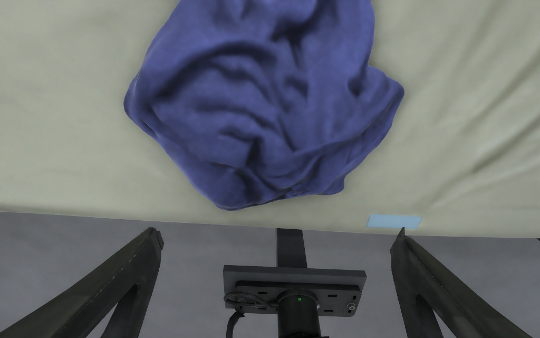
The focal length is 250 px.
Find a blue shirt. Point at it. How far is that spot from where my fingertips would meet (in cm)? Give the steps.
Where the fingertips would meet: pixel (276, 241), depth ≈ 10.1 cm
Blue shirt: pixel (258, 132), depth ≈ 20.6 cm
Ahead = object depth - fingertip depth = 20.6 - 10.1 = 10.5 cm
Right of the fingertips ≈ -1.2 cm
Down from the fingertips ≈ -5.8 cm
Distance = √(ahead² + right² + down²) = √(10.5² + (-1.2)² + (-5.8)²) = 12.1 cm
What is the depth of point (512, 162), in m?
0.309
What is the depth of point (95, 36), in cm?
24.7
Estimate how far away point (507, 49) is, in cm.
24.8
